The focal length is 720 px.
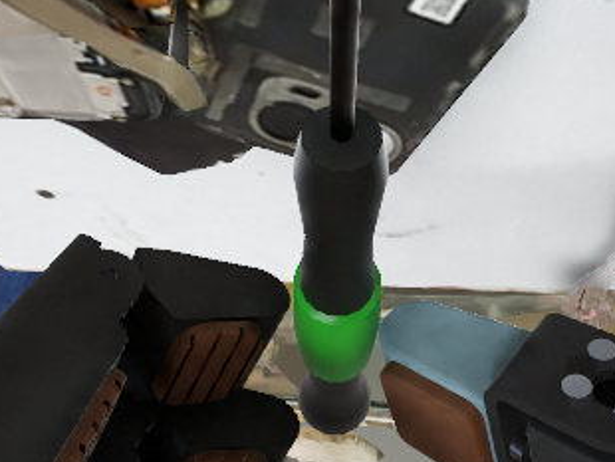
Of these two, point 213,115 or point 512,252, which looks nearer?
point 213,115

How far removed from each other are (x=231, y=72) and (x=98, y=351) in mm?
87

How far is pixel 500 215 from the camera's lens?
21.7 cm

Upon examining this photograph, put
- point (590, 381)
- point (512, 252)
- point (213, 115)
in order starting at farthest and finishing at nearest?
point (512, 252) → point (213, 115) → point (590, 381)

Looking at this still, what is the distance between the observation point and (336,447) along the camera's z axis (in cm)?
73.4

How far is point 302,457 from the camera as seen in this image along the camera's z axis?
2.690 ft

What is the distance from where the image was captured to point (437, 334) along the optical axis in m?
0.12

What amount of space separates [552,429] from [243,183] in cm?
14.2

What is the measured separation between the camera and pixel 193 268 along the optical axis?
0.12 metres

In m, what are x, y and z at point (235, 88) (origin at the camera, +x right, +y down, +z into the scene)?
(-0.018, -0.035, 0.170)

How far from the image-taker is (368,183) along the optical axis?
0.255 feet

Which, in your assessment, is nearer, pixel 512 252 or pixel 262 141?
pixel 262 141

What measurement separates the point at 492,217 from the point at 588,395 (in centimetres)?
12.9

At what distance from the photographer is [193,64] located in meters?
0.16

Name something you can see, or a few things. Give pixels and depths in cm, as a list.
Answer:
- black green screwdriver [354,201]: 7.9 cm

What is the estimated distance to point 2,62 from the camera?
162 mm

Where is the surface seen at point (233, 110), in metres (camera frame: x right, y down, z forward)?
(-0.019, -0.031, 0.178)

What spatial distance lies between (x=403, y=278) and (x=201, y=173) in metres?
0.09
